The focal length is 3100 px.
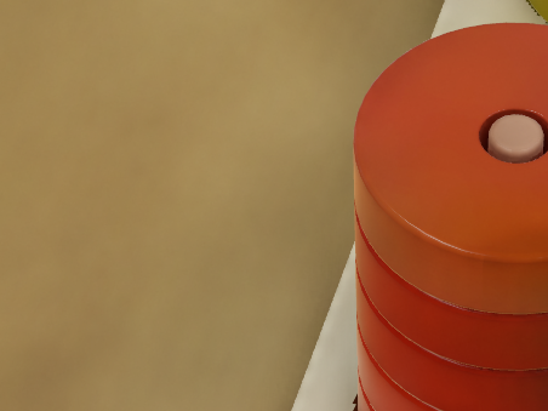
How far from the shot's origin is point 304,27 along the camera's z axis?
0.455m

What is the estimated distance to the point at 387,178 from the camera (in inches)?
13.79

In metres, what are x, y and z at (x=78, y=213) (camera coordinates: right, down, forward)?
(-0.027, 0.001, 0.432)

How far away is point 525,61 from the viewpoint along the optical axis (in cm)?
36.2

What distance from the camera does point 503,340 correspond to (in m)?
0.352

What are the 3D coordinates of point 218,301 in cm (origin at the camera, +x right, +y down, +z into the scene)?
(-0.7, 1.3, 42.1)

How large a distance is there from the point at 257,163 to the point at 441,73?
80 millimetres

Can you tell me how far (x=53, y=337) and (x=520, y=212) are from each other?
0.305 ft

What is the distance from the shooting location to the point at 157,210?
17.00 inches

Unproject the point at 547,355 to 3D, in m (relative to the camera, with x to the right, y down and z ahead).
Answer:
(0.031, 0.017, 0.355)

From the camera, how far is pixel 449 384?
1.185 feet

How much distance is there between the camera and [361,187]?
35.2cm

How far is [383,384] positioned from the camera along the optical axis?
0.372 meters

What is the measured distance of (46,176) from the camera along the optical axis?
0.437 meters
